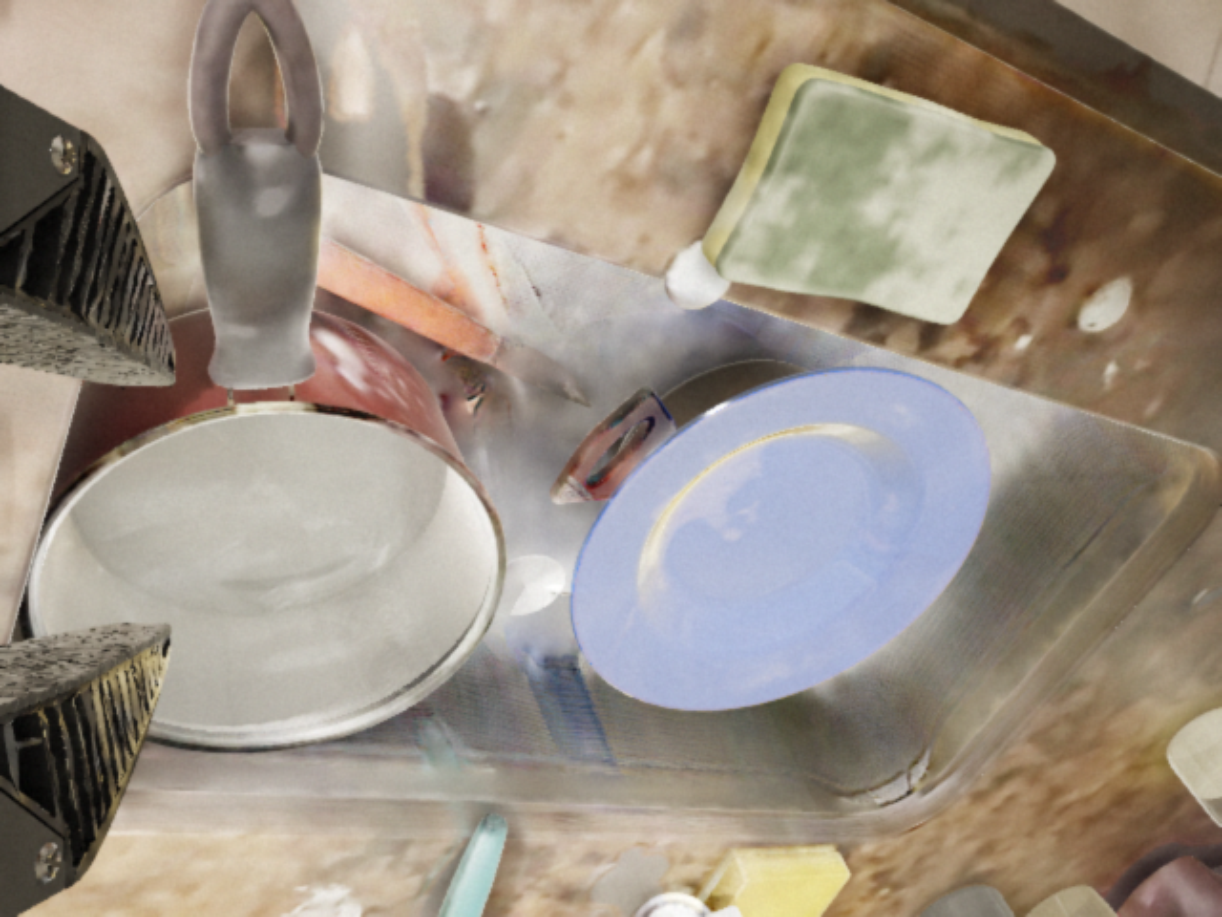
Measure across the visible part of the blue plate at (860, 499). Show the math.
Real size ≈ 23.0 cm
Edges: (590, 665), (969, 412)
Size in the image = √((969 − 590)² + (665 − 412)²) = 456 px
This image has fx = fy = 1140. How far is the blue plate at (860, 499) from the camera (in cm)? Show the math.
Depth = focal length × real size / size in the image = 1140 × 23.0 / 456 = 57.5 cm
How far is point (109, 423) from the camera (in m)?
0.436
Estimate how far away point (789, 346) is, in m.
0.612
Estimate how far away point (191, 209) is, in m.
0.466
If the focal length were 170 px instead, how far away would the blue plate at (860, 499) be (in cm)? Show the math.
Depth = focal length × real size / size in the image = 170 × 23.0 / 456 = 8.6 cm
